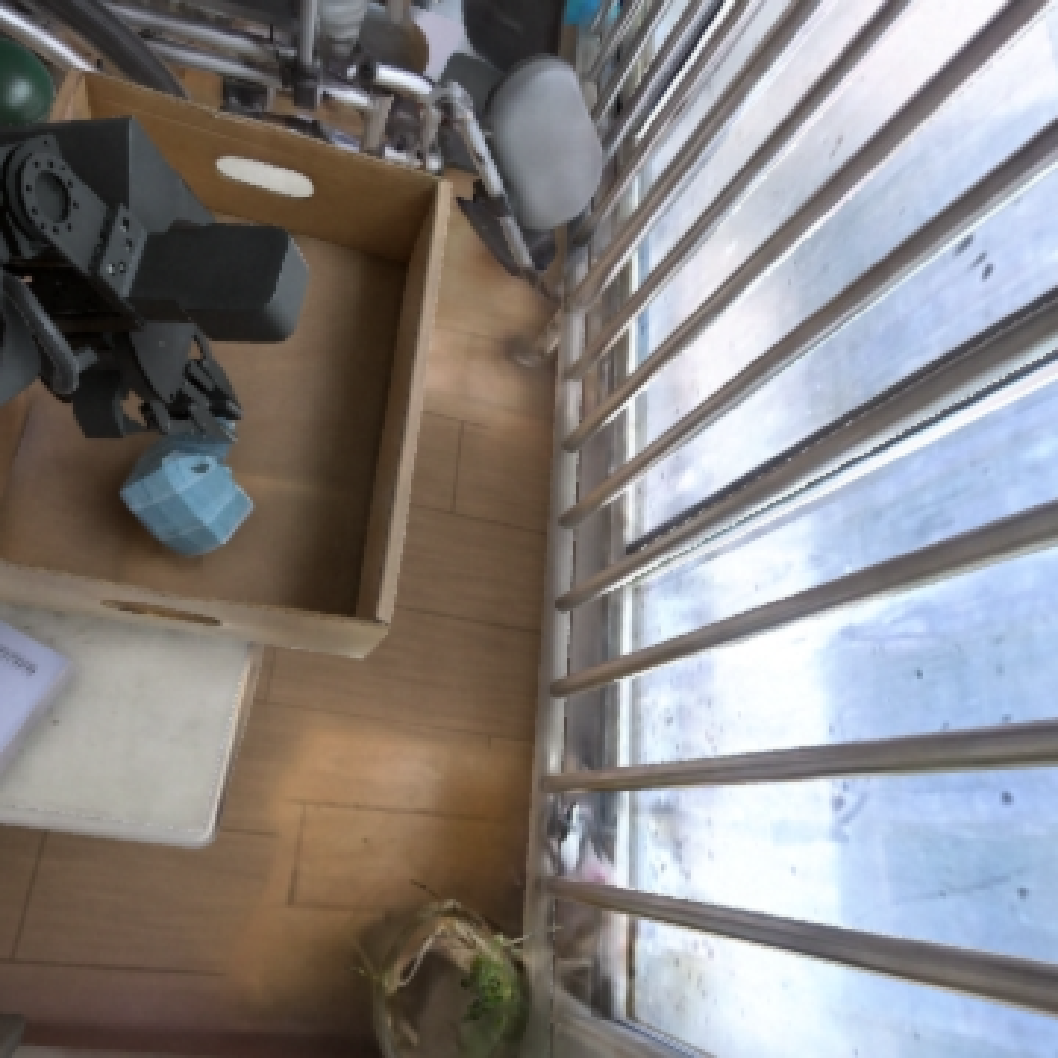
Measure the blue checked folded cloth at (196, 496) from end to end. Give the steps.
True size ≈ 8.5 cm
Edge pixels: (147, 447), (234, 534)
Size in the image = sqrt((234 - 147)^2 + (534 - 447)^2) = 123 px
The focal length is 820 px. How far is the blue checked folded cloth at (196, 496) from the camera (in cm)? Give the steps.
Distance from the camera = focal length * true size / size in the image = 820 * 8.5 / 123 = 56.7 cm
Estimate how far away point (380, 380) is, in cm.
66.7
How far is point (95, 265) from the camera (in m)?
0.37
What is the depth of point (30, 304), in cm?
34.0
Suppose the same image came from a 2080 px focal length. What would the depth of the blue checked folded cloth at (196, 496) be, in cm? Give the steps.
Distance from the camera = focal length * true size / size in the image = 2080 * 8.5 / 123 = 143.7 cm
